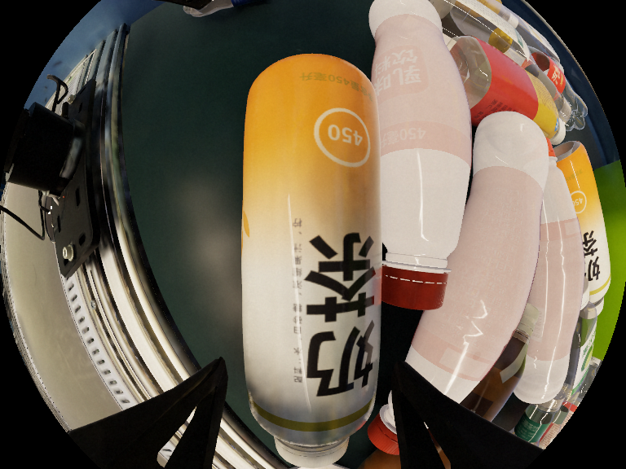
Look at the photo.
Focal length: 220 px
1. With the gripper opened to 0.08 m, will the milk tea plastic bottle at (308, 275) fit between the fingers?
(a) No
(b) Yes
(b)
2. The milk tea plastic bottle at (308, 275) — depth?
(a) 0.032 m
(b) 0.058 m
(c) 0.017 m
(b)
